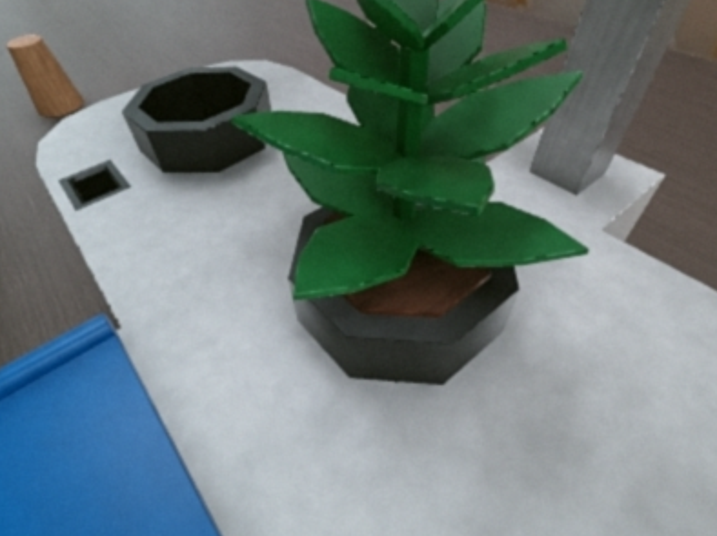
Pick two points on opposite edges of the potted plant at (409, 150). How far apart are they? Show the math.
Physical span ≈ 6.3 cm
Edges: (305, 4), (516, 299)
Span in pixels = √((516 − 305)² + (299 − 4)²) = 363 px
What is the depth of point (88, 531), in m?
0.068
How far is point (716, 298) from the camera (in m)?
0.096
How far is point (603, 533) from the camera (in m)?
0.068
